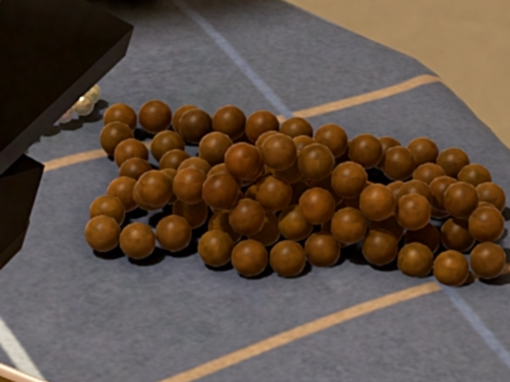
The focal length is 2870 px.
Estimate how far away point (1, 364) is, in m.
0.544
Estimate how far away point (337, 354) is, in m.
0.632
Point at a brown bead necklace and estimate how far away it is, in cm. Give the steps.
Location: (342, 210)
Opposite edges: (118, 171), (503, 231)
Size in the image = sqrt((503 - 118)^2 + (231 - 171)^2) = 390 px
Real size: about 9.5 cm
Distance = focal length * real size / size in the image = 2870 * 9.5 / 390 = 69.9 cm
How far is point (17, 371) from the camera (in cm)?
54.2
